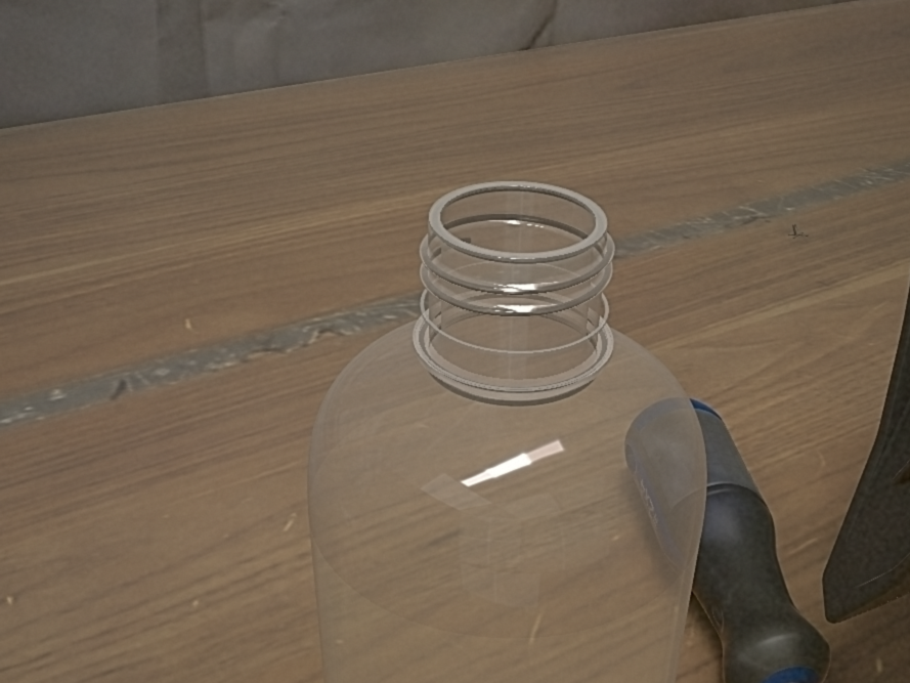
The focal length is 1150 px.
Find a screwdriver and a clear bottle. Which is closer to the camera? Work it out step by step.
Screwdriver: pixel (742, 603), depth ≈ 30.7 cm
Clear bottle: pixel (562, 573), depth ≈ 15.3 cm
Depths: 15.3 < 30.7
Answer: clear bottle
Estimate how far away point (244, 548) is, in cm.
35.3
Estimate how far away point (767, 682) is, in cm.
29.3
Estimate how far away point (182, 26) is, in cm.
64.0
